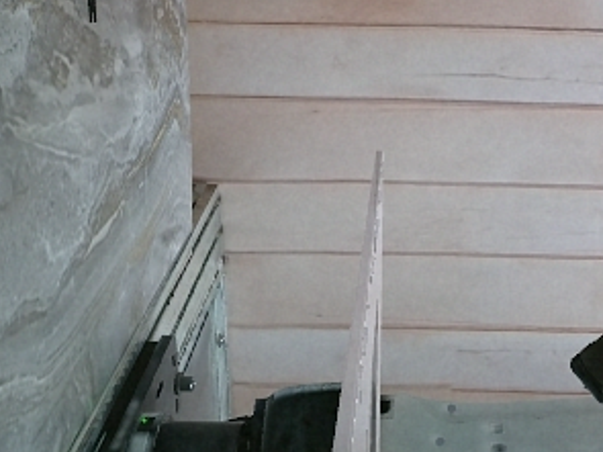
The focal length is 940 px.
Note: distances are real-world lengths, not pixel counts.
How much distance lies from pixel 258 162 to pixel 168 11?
0.710 feet

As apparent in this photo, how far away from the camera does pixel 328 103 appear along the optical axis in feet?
2.62

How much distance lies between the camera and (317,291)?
0.87 metres

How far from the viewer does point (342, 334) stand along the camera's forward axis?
0.89m

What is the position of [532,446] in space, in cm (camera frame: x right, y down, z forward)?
(11.8, 11.3, 48.1)

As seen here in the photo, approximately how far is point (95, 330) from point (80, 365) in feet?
0.08

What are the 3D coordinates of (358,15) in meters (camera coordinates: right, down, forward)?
(0.047, -0.174, 0.764)

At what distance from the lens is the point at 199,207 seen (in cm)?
79.0

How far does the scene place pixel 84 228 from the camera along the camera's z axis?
0.50 metres

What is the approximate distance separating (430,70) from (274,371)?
12.83 inches

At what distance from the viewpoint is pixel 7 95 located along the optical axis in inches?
15.54

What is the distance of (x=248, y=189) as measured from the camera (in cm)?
83.6

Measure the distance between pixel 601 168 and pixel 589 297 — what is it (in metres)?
0.13

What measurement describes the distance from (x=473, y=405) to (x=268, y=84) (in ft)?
1.25

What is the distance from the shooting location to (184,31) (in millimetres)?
681

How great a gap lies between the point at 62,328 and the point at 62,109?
10.7cm

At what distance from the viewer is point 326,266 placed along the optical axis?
86.3 centimetres

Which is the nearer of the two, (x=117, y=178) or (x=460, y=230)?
(x=117, y=178)

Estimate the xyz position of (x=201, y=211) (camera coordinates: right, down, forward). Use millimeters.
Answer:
(-81, -13, 783)
